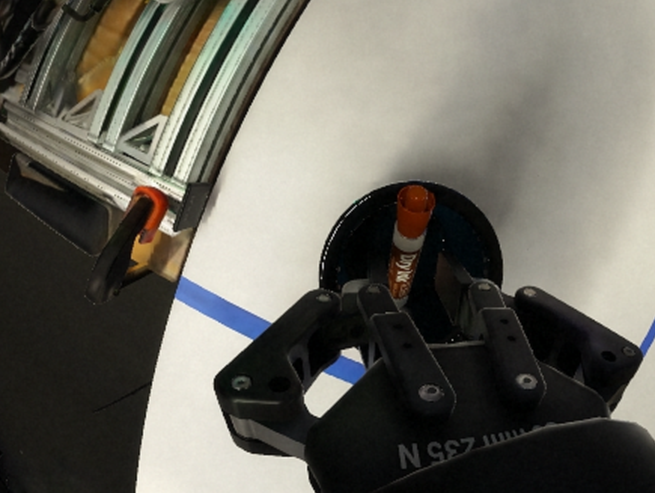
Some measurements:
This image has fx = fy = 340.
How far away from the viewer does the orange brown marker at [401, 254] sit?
It's roughly 18.1 centimeters from the lens.
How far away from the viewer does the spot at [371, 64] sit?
It's roughly 23.8 centimeters from the lens.
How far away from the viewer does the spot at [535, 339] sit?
It's roughly 12.0 centimeters from the lens.
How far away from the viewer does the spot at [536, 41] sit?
It's roughly 22.1 centimeters from the lens.
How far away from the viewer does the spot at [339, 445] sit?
It's roughly 6.5 centimeters from the lens.
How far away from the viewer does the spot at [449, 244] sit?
It's roughly 23.9 centimeters from the lens.
